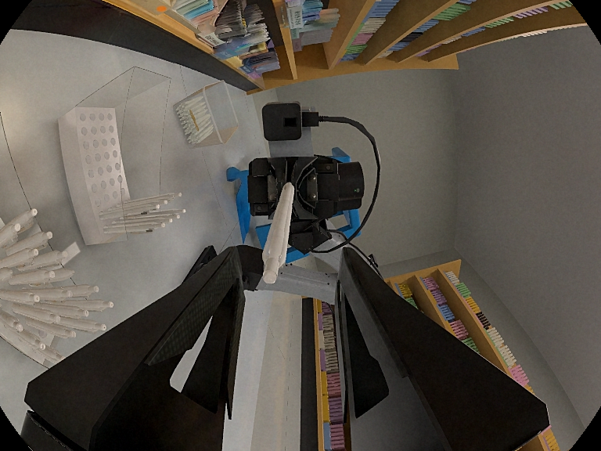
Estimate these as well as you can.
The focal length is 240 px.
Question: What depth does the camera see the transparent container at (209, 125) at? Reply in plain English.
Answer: Estimated at 0.510 m.

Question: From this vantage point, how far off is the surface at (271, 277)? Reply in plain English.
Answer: Around 0.076 m.

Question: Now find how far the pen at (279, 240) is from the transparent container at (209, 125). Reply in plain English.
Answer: That's roughly 0.524 m.

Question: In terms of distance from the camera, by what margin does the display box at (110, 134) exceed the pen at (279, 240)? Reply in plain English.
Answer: Something like 0.084 m.

